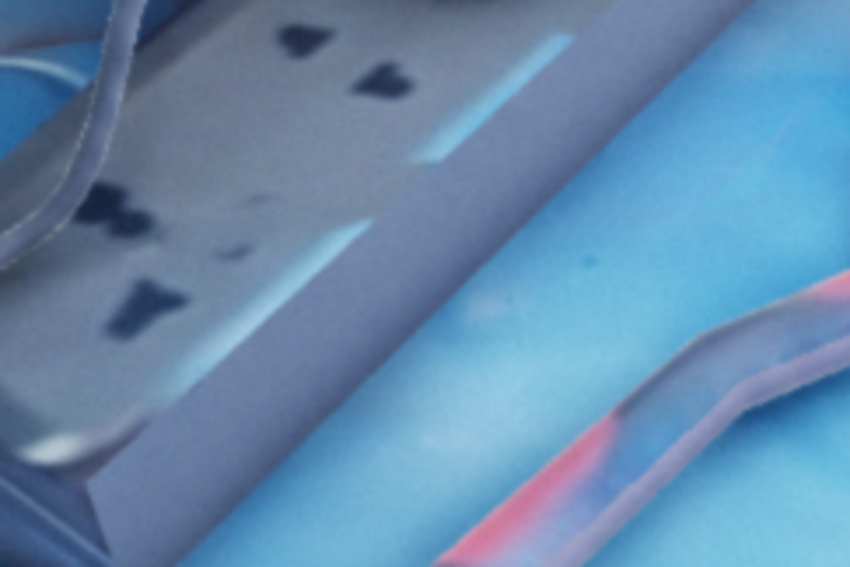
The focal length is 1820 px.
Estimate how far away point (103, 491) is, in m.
0.225
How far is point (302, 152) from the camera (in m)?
0.260
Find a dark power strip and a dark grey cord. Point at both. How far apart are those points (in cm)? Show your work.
Dark power strip: pixel (243, 173), depth ≈ 25.8 cm
Dark grey cord: pixel (120, 29), depth ≈ 23.6 cm
Offset across the image ≈ 2.3 cm
Depth offset = 25.8 - 23.6 = 2.2 cm
Straight-line distance = sqrt(offset across the image^2 + depth offset^2) = sqrt(2.3^2 + 2.2^2) = 3.2 cm
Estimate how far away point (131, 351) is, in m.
0.236
